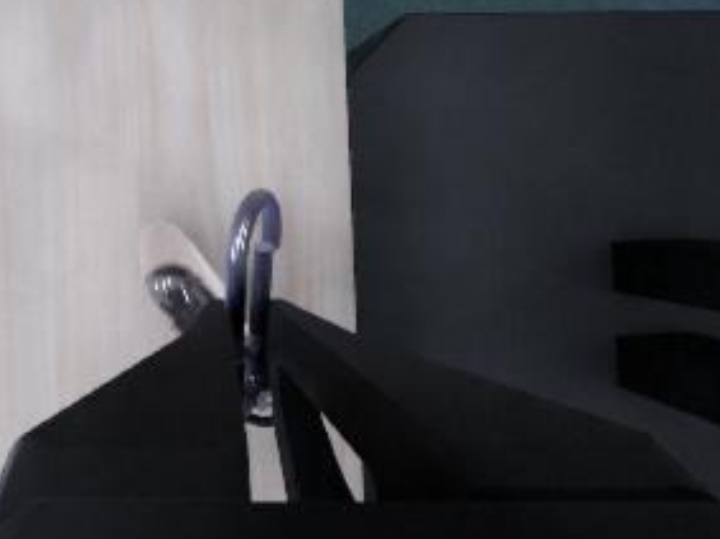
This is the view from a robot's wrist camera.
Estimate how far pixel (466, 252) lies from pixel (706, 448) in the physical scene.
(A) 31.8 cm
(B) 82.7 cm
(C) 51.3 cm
A

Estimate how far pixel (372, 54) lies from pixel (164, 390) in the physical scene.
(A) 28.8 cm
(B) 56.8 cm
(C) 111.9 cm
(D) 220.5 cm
B

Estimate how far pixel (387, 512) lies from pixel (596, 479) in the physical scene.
1.6 cm.

